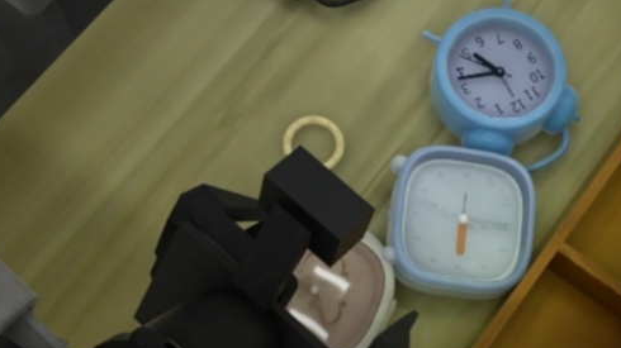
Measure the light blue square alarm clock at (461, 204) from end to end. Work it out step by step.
Real size ≈ 9.4 cm
Edge pixels: (452, 297), (467, 148)
Apparent size = √((467 - 452)² + (297 - 148)²) = 150 px
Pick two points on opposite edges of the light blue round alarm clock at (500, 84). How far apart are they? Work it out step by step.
Real size ≈ 11.1 cm
Edge pixels: (468, 15), (539, 169)
Apparent size = √((539 - 468)² + (169 - 15)²) = 170 px
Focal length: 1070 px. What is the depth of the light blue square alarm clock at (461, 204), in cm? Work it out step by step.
Distance from the camera = focal length · real size / apparent size = 1070 · 9.4 / 150 = 67.1 cm
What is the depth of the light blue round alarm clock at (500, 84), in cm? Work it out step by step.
Distance from the camera = focal length · real size / apparent size = 1070 · 11.1 / 170 = 69.9 cm
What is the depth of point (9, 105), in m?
1.15
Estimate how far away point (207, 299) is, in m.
0.47
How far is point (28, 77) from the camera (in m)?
1.05
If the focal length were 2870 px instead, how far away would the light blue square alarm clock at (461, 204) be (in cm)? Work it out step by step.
Distance from the camera = focal length · real size / apparent size = 2870 · 9.4 / 150 = 179.9 cm
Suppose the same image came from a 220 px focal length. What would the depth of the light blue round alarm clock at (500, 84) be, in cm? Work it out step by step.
Distance from the camera = focal length · real size / apparent size = 220 · 11.1 / 170 = 14.4 cm
